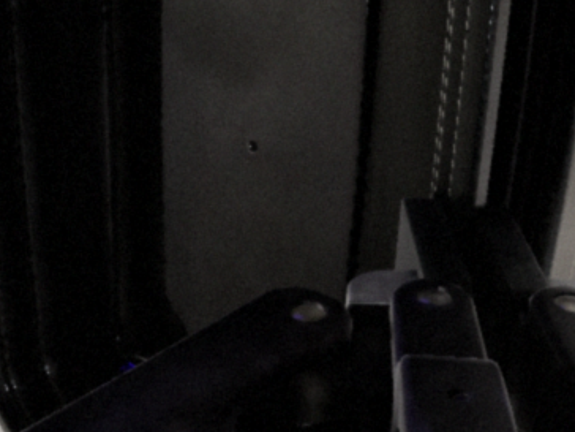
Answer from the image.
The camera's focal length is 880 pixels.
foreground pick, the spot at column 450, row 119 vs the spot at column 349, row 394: The spot at column 349, row 394
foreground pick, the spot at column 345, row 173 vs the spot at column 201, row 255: The spot at column 345, row 173
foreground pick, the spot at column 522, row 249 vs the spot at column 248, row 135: The spot at column 522, row 249
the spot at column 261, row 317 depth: 12 centimeters
